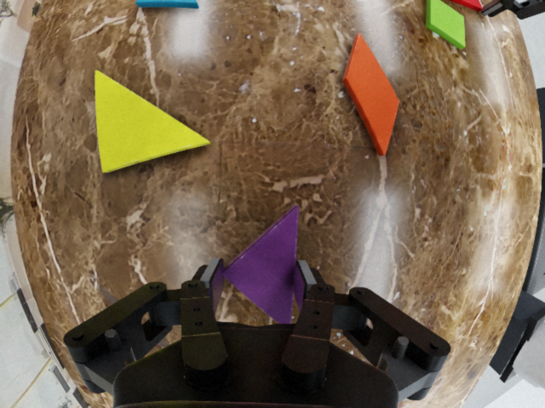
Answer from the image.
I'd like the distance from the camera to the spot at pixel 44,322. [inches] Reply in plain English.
Measured from the camera, the spot at pixel 44,322 is 7.6 inches away.

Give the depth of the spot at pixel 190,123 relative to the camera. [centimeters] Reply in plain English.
The depth of the spot at pixel 190,123 is 16.9 centimeters.

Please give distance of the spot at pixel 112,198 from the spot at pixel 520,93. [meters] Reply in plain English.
The distance from the spot at pixel 112,198 to the spot at pixel 520,93 is 0.482 meters.

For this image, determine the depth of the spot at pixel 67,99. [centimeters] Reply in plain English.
The spot at pixel 67,99 is at a depth of 15.8 centimeters.

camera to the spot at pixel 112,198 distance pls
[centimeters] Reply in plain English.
The z-distance from the camera to the spot at pixel 112,198 is 17.4 centimeters.

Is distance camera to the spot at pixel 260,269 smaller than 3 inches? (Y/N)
N

